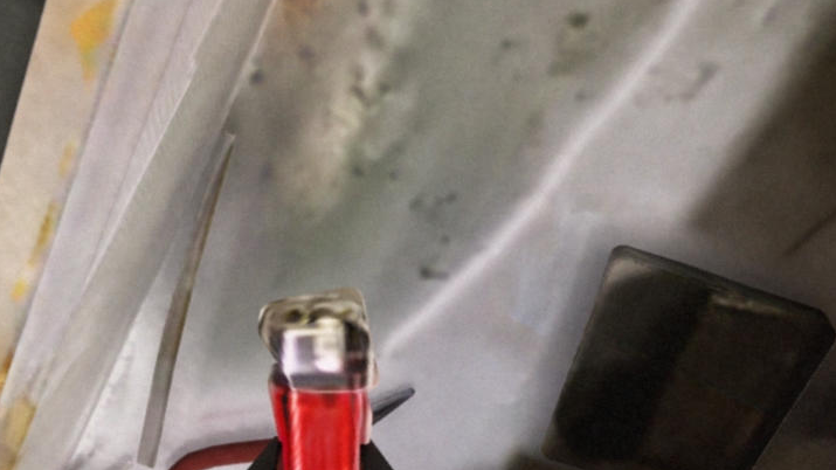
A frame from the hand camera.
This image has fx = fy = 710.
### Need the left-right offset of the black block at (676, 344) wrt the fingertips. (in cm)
Right by 11.2 cm

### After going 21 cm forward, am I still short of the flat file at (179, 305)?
Nope

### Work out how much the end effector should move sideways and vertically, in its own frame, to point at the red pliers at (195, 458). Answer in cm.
Left by 5.7 cm, down by 7.6 cm

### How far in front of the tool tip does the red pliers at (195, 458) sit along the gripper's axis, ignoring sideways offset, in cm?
~11.0 cm

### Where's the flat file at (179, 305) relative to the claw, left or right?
Left

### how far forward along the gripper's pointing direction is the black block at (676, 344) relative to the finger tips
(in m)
~0.048 m

